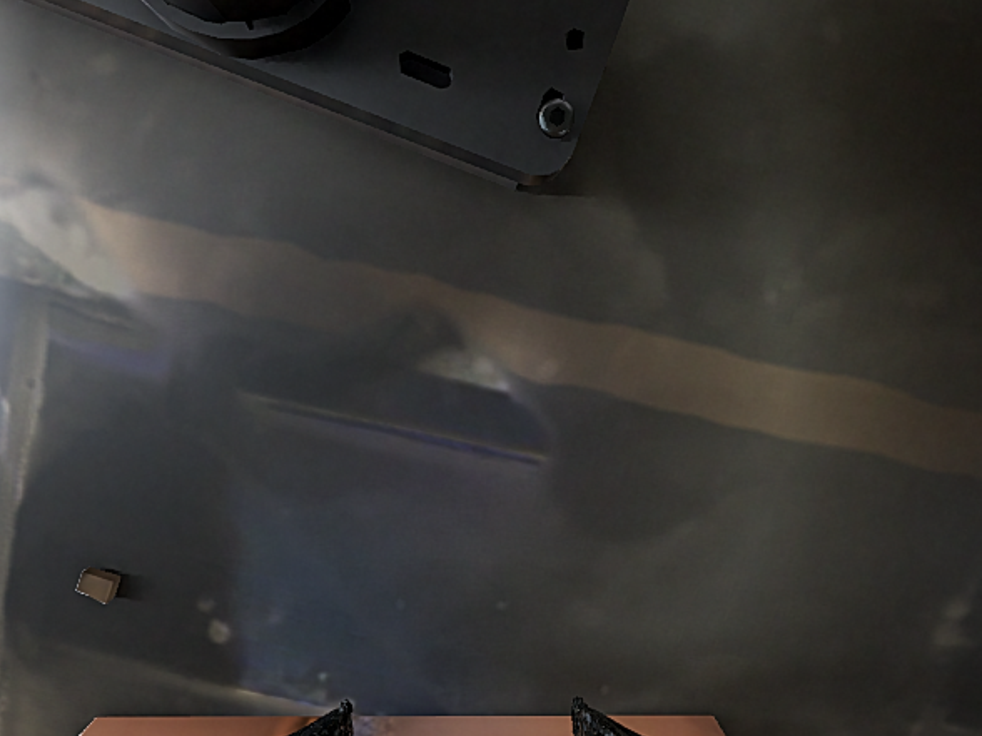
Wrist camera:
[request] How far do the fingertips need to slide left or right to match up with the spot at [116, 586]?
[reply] 13.7cm left
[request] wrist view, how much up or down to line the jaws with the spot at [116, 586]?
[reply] 3.9cm up
